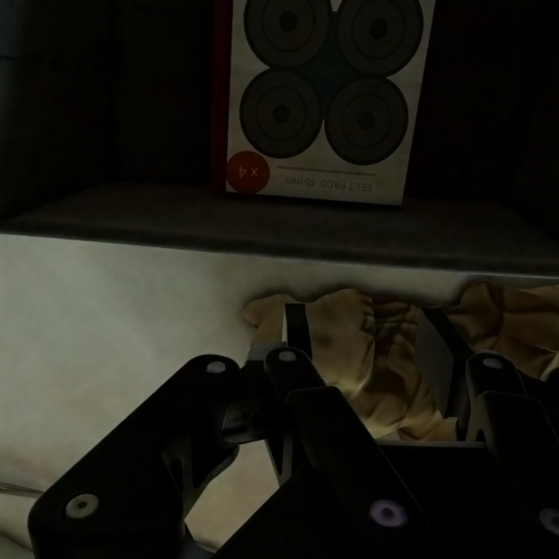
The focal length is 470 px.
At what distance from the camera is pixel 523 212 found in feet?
0.950

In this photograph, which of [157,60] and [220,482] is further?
[220,482]

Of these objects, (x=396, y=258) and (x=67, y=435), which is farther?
(x=67, y=435)

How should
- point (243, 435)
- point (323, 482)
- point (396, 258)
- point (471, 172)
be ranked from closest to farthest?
point (323, 482) < point (243, 435) < point (396, 258) < point (471, 172)

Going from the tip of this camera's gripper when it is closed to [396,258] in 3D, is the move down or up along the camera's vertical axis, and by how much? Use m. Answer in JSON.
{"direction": "up", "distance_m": 0.028}

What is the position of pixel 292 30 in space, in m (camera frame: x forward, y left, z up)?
(0.253, -0.007, 0.135)

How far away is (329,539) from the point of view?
0.239 feet

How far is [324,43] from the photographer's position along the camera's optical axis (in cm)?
25.5

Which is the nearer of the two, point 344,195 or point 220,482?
point 344,195

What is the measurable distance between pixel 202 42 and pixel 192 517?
15.39 inches

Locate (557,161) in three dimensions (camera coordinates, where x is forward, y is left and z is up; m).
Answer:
(0.263, -0.157, 0.066)

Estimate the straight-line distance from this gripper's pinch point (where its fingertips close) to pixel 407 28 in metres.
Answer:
0.179

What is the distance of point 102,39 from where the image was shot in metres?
0.283

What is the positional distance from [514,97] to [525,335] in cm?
15.7

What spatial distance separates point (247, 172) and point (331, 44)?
84 mm

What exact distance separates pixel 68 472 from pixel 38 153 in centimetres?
19.7

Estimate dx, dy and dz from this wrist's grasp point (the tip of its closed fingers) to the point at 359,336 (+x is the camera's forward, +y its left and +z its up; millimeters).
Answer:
(140, -24, -20)

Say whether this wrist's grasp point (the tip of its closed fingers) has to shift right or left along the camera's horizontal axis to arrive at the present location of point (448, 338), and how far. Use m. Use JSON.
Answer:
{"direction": "right", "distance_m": 0.022}

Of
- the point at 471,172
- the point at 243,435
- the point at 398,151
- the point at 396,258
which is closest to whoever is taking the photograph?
the point at 243,435

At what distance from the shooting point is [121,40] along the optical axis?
0.290 m

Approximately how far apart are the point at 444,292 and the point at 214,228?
20.1cm

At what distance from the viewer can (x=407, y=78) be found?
26.0 centimetres

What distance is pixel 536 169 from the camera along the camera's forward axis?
0.284 meters

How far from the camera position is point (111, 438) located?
90 mm

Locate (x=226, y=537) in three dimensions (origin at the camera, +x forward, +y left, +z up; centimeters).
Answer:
(43.3, 5.0, -24.0)

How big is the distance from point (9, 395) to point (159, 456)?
1.201 feet

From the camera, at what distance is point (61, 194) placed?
0.257 m
